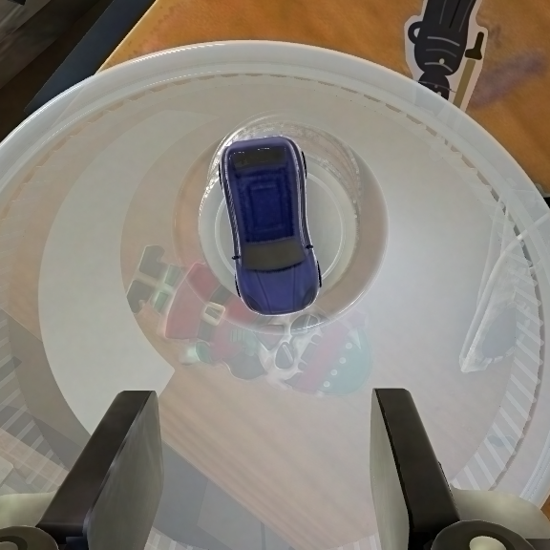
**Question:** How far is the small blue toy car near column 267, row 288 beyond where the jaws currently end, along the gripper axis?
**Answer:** Approximately 111 millimetres.

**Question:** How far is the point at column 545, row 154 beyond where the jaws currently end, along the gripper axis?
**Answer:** Approximately 255 millimetres.

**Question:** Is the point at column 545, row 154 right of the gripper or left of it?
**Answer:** Right, judging by the image.

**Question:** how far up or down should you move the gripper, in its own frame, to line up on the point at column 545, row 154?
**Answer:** It's 33 millimetres up in the gripper's frame.

